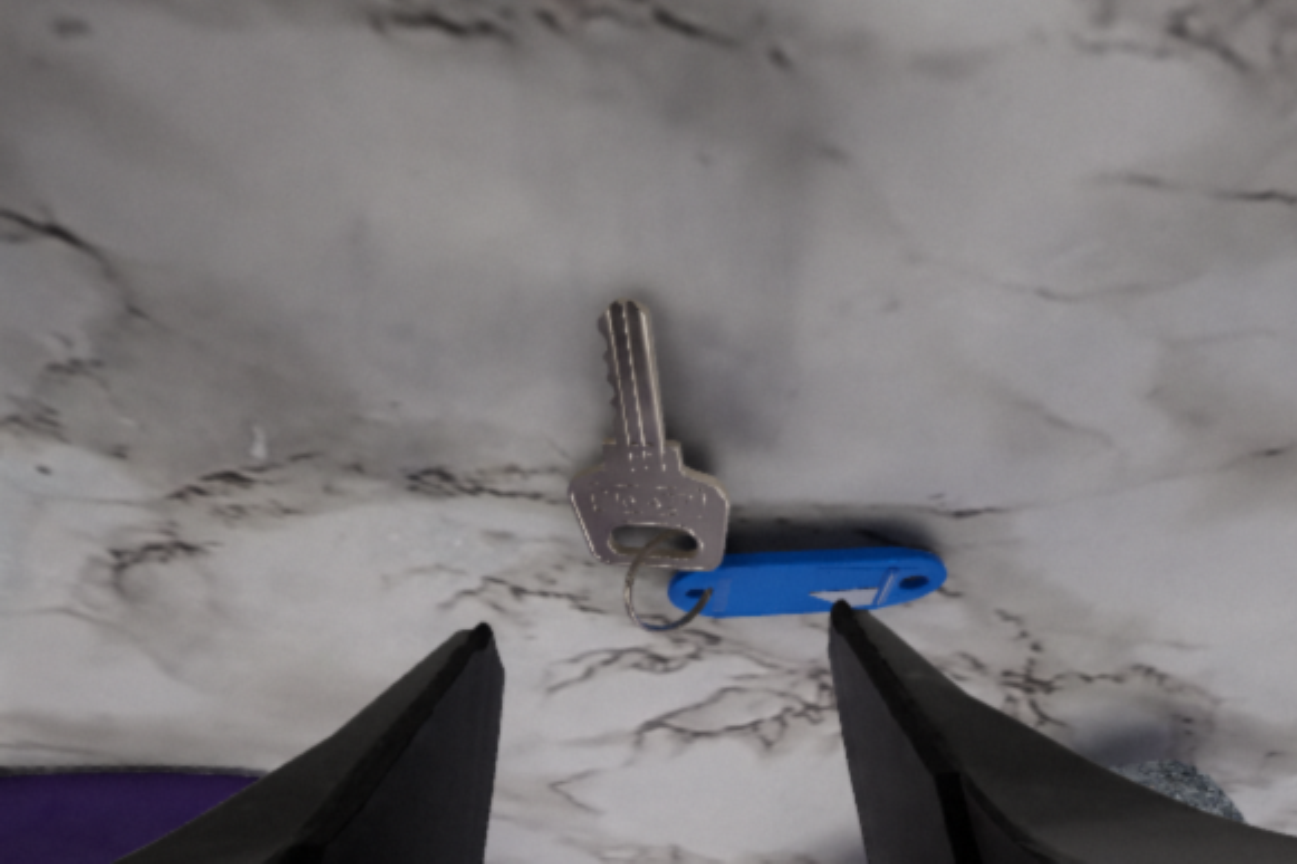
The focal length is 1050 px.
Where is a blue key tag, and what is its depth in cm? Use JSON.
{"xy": [880, 574], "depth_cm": 18.0}
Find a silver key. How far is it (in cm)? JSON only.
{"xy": [637, 447], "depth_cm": 15.8}
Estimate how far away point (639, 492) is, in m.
0.16
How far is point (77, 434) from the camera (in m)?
0.15
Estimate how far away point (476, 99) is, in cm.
12.4
